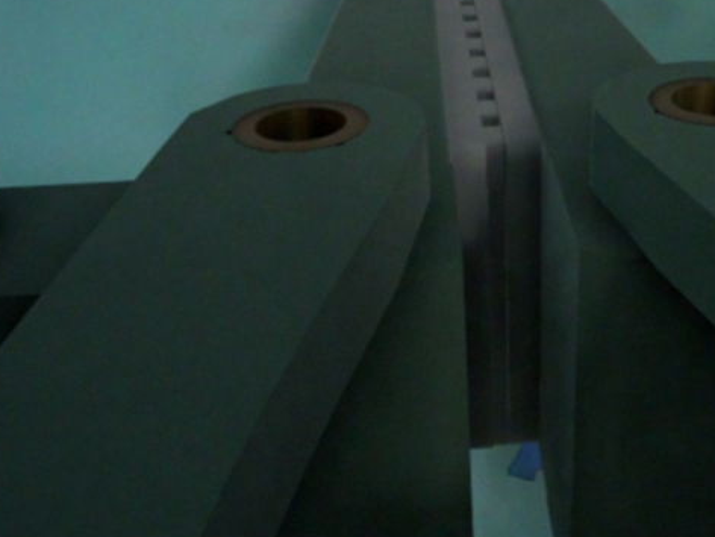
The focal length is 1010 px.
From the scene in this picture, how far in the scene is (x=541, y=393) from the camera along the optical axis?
0.062 metres

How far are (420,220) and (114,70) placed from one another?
11.6 cm

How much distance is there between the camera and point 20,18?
5.81 inches

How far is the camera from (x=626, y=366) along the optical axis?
0.145 feet

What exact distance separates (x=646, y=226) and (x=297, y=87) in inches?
0.72

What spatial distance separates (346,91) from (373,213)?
1.3cm

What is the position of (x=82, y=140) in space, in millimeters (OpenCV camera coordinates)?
(-41, -19, 156)

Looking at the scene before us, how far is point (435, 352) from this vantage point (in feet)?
0.145

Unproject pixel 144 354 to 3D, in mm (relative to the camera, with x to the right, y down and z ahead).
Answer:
(-6, 2, 30)

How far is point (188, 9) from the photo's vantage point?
0.146 m

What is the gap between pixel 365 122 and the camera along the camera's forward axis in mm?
44

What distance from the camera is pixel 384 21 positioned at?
0.074 meters

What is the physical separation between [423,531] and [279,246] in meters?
0.020

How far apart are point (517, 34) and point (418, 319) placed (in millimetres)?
33

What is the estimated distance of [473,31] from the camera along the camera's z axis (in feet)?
0.242

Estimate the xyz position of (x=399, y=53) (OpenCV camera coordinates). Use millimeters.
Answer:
(3, -14, 67)

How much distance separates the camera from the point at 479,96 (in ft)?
0.207

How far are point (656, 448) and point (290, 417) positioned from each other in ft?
0.078
